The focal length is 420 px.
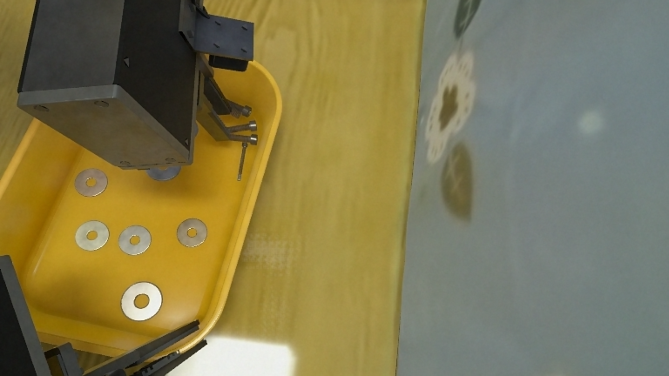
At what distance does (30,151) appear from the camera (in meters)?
0.297

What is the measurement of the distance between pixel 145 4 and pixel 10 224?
0.661 feet

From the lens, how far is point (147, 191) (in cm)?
35.9

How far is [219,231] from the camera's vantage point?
36.2 cm

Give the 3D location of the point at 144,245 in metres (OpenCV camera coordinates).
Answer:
(-0.155, 0.046, 0.345)

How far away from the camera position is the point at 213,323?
0.284 m

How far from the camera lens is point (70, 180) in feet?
1.135

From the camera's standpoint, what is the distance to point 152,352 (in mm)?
257

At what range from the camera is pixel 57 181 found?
0.333 m

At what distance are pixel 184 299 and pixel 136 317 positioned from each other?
0.036 meters

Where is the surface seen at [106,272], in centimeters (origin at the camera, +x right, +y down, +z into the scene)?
(-17.9, 6.7, 33.3)

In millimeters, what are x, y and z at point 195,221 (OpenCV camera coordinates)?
(-118, 28, 359)

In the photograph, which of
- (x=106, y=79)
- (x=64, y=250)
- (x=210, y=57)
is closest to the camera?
(x=106, y=79)

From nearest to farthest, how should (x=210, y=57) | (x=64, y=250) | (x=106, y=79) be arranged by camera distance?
1. (x=106, y=79)
2. (x=210, y=57)
3. (x=64, y=250)

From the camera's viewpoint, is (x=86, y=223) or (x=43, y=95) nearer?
(x=43, y=95)

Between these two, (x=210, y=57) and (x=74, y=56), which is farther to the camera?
(x=210, y=57)

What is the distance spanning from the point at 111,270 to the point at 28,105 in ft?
0.651

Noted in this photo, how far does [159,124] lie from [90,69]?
3.9 centimetres

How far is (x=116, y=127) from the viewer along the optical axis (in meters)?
0.192

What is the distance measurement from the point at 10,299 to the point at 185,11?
0.553 ft

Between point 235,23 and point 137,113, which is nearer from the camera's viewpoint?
point 137,113

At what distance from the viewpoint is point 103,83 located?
17.0 cm

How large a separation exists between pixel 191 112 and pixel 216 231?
0.145 metres
